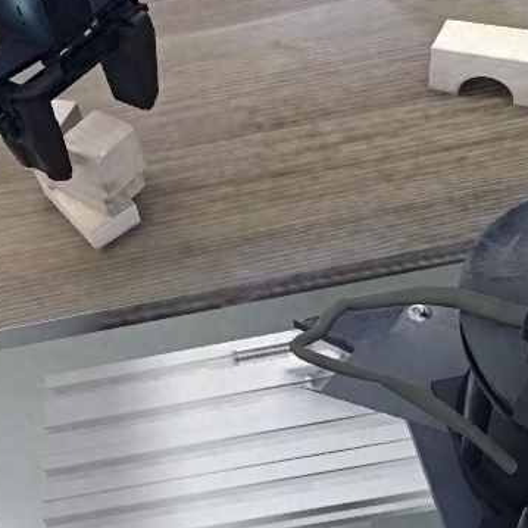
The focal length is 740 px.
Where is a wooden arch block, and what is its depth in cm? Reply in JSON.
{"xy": [486, 53], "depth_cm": 40.2}
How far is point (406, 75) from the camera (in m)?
0.45
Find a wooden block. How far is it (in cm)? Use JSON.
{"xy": [116, 141], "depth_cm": 36.3}
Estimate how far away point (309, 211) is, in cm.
38.4
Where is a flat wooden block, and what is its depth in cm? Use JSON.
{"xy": [96, 222], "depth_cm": 38.7}
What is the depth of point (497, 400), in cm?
20.7
